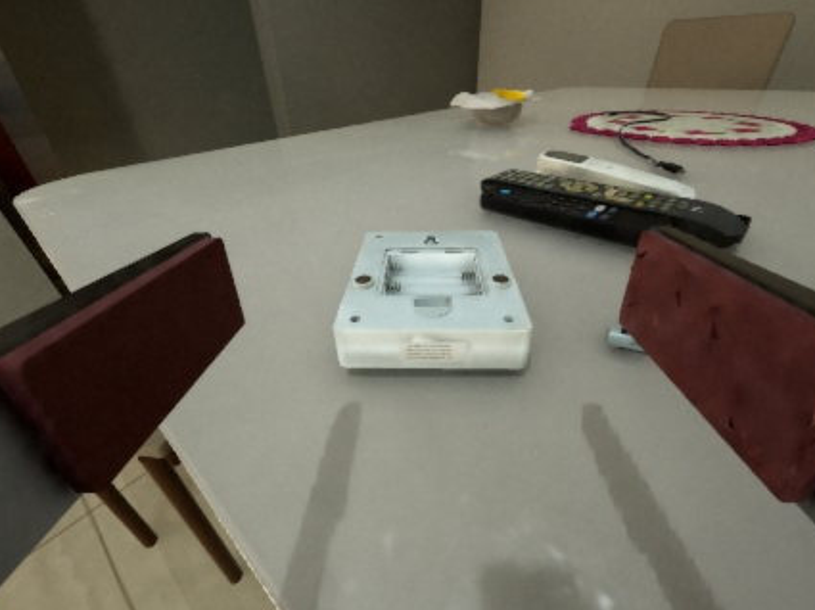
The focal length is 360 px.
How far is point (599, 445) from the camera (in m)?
0.13
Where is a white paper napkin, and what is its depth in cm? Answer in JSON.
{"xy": [461, 98], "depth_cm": 70.5}
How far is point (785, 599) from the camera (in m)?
0.09
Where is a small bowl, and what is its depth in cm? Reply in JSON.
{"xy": [491, 117], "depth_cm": 68.5}
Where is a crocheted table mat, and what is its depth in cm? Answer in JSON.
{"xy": [737, 131], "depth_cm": 59.1}
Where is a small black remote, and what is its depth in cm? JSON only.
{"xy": [557, 211], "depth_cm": 27.6}
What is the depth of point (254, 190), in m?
0.40
